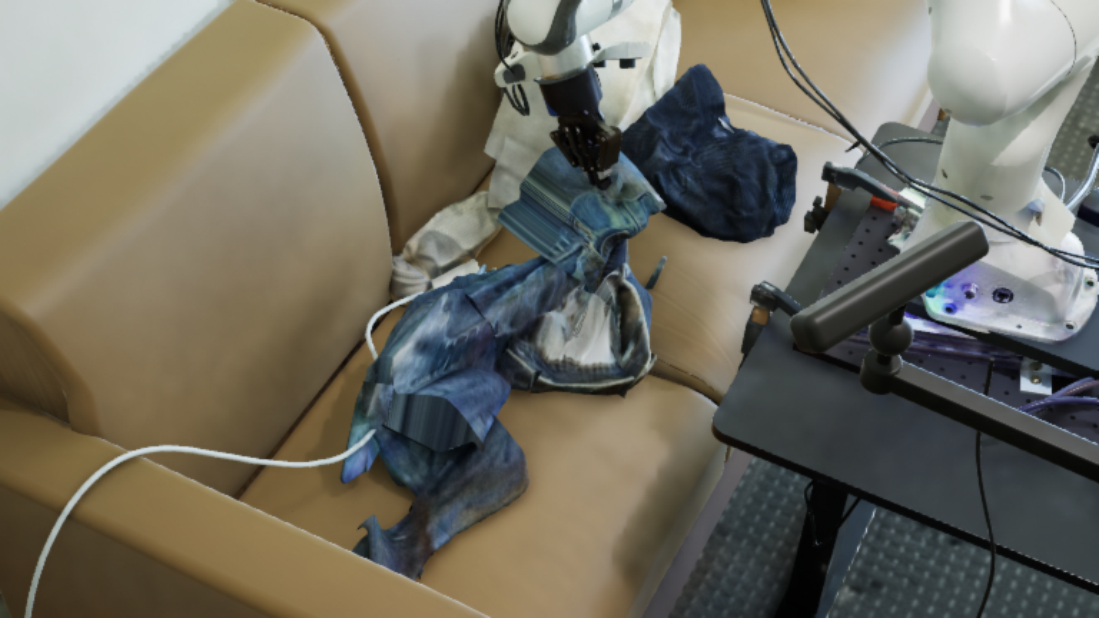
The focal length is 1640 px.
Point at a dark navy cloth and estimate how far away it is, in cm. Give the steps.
Position in the image: (731, 165)
Edge pixels: (649, 106), (776, 227)
Span in pixels = sqrt((776 - 649)^2 + (227 - 106)^2) = 175 px
Actual span ≈ 26.0 cm
Distance = focal length * actual span / span in pixels = 1640 * 26.0 / 175 = 243.7 cm
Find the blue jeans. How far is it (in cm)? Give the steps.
Position in the image: (458, 454)
Edge pixels: (357, 530), (656, 194)
Span in pixels = sqrt((656 - 357)^2 + (530 - 194)^2) = 450 px
Actual span ≈ 59.5 cm
Distance = focal length * actual span / span in pixels = 1640 * 59.5 / 450 = 216.8 cm
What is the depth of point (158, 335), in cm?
191.0
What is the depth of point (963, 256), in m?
1.221
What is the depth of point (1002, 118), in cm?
161.9
